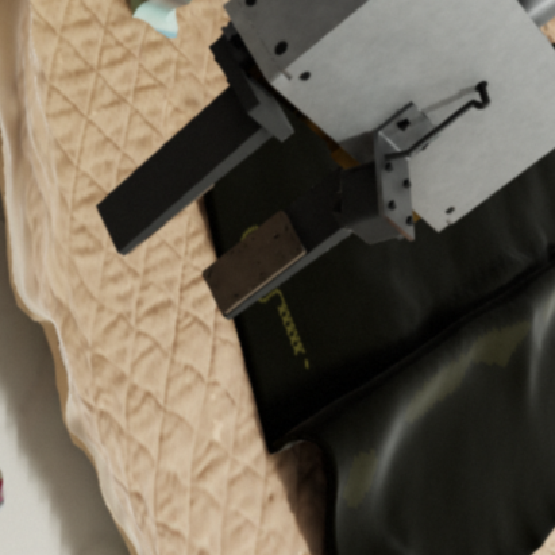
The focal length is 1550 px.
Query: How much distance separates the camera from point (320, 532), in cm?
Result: 88.3
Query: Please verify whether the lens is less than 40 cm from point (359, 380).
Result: no
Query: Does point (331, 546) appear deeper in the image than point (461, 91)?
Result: yes
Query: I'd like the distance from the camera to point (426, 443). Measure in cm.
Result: 99.4
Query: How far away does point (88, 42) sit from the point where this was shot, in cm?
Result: 80.4
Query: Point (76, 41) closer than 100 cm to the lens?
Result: yes
